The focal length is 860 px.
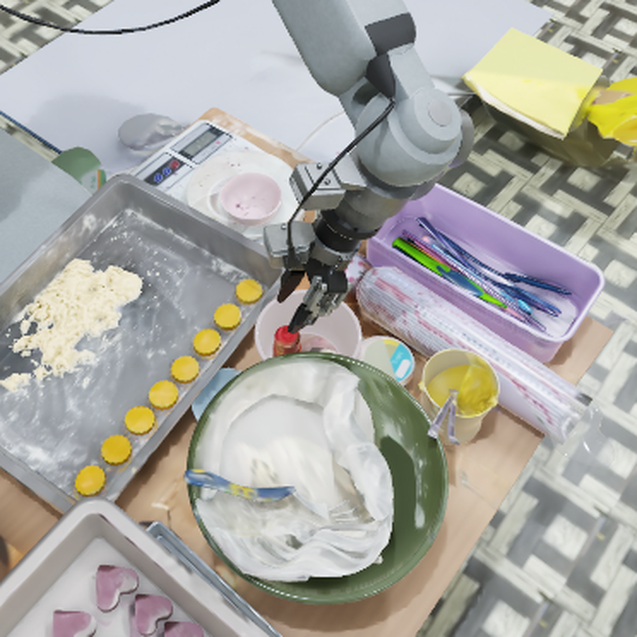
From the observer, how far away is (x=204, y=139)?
4.219 ft

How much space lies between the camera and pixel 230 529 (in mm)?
886

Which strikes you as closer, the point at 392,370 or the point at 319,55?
the point at 319,55

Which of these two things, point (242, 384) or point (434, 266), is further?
point (434, 266)

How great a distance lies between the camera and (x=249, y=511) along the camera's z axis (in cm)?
92.1

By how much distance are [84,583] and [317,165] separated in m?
0.50

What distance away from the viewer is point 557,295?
118.6 cm

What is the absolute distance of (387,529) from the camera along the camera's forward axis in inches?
33.17

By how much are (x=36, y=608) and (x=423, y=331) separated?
1.759 ft

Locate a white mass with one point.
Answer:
[291,401]

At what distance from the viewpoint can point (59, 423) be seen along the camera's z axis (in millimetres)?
1043

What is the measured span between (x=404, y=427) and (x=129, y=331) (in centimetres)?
38.1

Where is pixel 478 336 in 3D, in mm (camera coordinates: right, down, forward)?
(192, 18, 1064)

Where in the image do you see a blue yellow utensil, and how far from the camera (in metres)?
(257, 495), 0.917 metres

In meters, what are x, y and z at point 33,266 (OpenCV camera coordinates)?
(-0.379, -0.070, 1.113)

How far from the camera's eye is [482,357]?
1.05 m

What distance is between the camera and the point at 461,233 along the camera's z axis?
1.21 m

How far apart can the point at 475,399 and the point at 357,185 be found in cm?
33.8

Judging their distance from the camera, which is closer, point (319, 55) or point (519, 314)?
point (319, 55)
